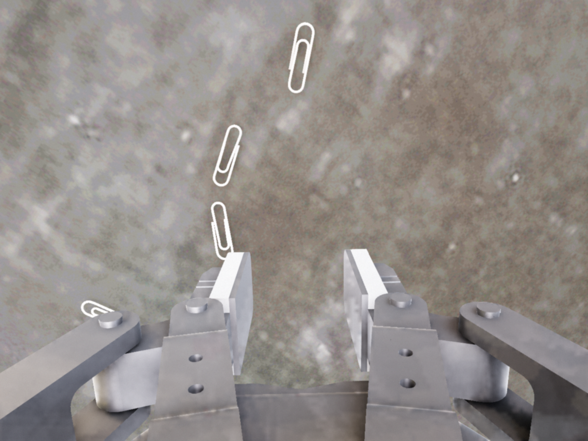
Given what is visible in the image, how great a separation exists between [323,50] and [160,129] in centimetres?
8.1

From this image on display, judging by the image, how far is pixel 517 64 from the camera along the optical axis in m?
0.213

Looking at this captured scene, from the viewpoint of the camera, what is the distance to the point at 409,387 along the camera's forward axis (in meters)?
0.078

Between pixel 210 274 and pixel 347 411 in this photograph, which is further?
pixel 210 274

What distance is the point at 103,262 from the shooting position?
242 millimetres

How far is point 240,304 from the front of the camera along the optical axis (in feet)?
0.437

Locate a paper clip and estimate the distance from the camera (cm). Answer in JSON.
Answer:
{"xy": [227, 230], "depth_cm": 23.3}

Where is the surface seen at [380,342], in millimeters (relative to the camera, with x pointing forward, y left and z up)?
(89, -16, -22)

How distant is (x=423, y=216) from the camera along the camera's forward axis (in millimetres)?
233

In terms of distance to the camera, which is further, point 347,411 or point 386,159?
point 386,159

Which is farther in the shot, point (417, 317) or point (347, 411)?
point (417, 317)

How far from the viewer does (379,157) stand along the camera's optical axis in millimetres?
225

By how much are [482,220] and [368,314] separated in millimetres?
134

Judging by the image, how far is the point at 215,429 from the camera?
0.064 meters

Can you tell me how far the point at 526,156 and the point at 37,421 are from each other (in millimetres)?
215

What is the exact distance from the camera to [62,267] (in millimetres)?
243

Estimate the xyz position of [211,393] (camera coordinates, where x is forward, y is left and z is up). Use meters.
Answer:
(0.076, 0.013, -0.027)

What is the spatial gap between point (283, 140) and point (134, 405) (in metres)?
0.141
